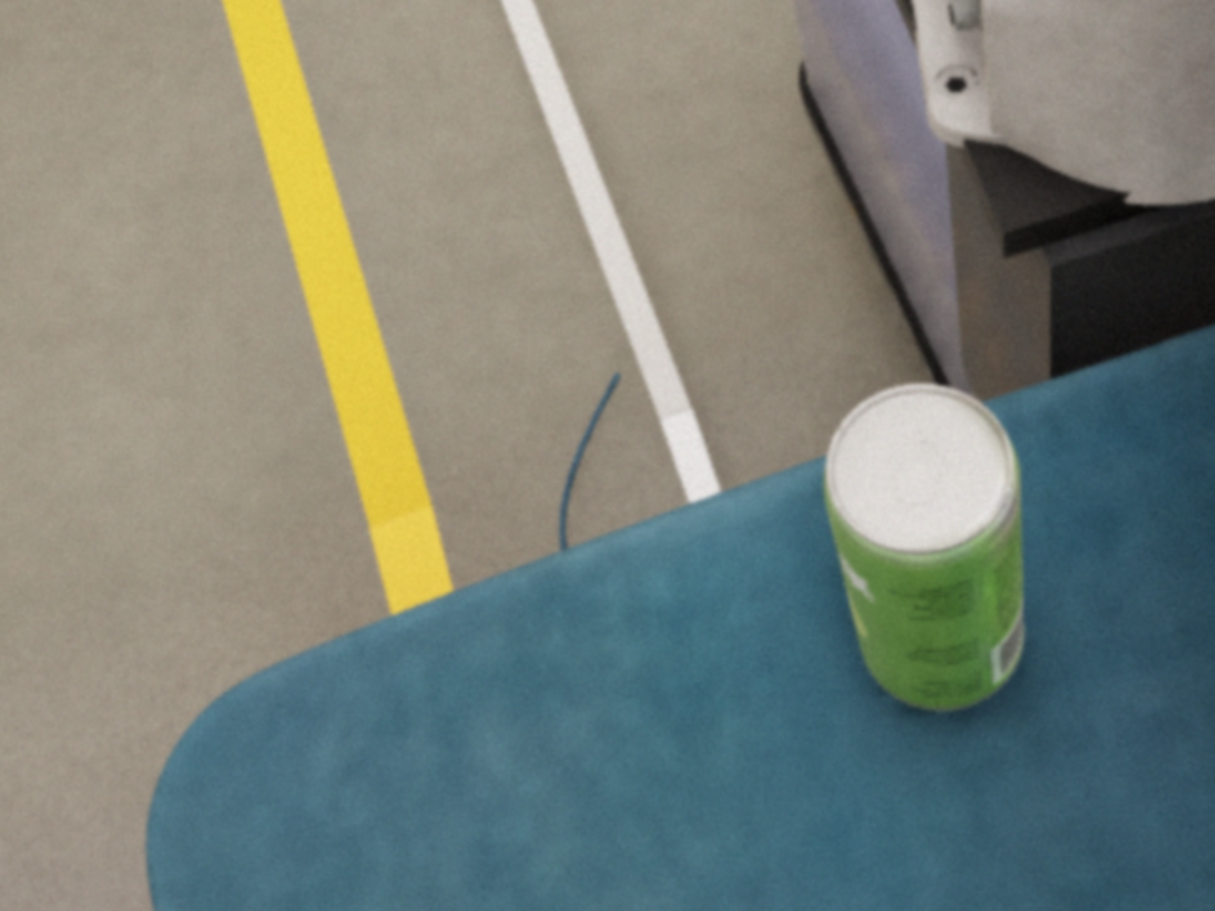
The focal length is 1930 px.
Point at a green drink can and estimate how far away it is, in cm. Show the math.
Location: (957, 531)
Edges: (836, 550), (1020, 544)
Span in pixels = √((1020 - 836)² + (550 - 544)²) = 184 px
Actual span ≈ 5.4 cm
Depth = focal length · actual span / span in pixels = 1930 · 5.4 / 184 = 56.6 cm
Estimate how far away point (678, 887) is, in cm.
66.8
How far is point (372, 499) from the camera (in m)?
1.60
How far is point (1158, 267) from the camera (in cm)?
76.8
